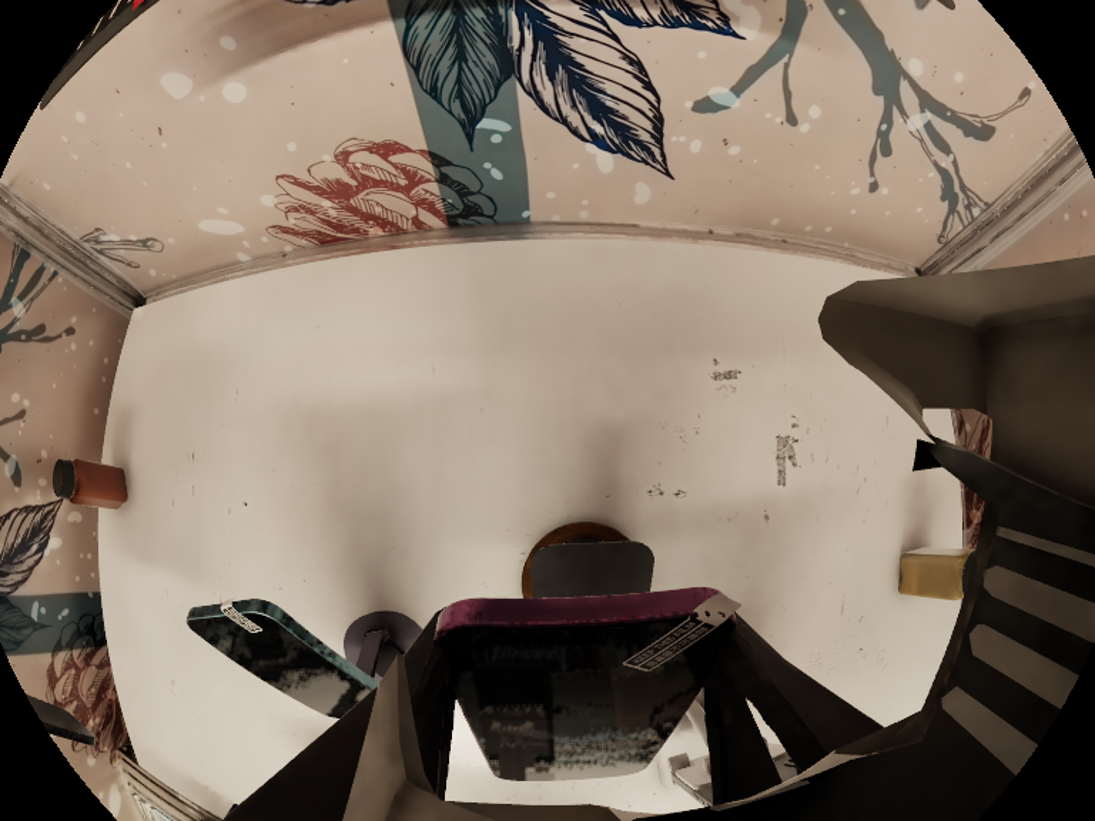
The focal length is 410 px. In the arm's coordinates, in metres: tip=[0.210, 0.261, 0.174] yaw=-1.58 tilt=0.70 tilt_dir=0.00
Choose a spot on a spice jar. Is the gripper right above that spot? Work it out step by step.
Spice jar: at (920, 572)
Going straight down, the gripper lands at: (566, 569)
Error right in the picture ≈ 0.344 m
Error up in the picture ≈ -0.057 m
Picture right, in the arm's axes = (cos(yaw), sin(yaw)) = (cos(-1.58), sin(-1.58)) = (-0.009, -1.000)
Picture up, in the arm's axes = (-sin(yaw), cos(yaw)) = (1.000, -0.009)
Move = error right * picture right + error up * picture up = 0.344 * (-0.009, -1.000) + (-0.057) * (1.000, -0.009) = (-0.060, -0.343) m
Goal = tip + move = (0.210, 0.261) + (-0.060, -0.343) = (0.150, -0.082) m
Distance to move = sqrt((-0.060)^2 + (-0.343)^2) = 0.348 m
Lined up (within 0.02 m)? 0.348 >= 0.02, so no
